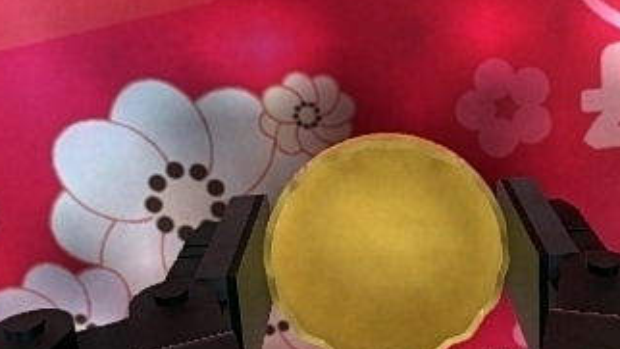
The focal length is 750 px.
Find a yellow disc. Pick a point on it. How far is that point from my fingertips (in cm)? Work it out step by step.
Where the fingertips would meet: at (386, 239), depth ≈ 15.1 cm
Yellow disc: at (434, 251), depth ≈ 16.0 cm
Forward = object depth − fingertip depth = 16.0 − 15.1 = 0.9 cm
Right of the fingertips ≈ 1.0 cm
Down from the fingertips ≈ 0.4 cm
Straight-line distance = √(forward² + right² + down²) = √(0.9² + 1.0² + 0.4²) = 1.4 cm
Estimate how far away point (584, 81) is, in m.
0.166
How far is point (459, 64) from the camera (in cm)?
16.4
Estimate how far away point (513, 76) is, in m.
0.165
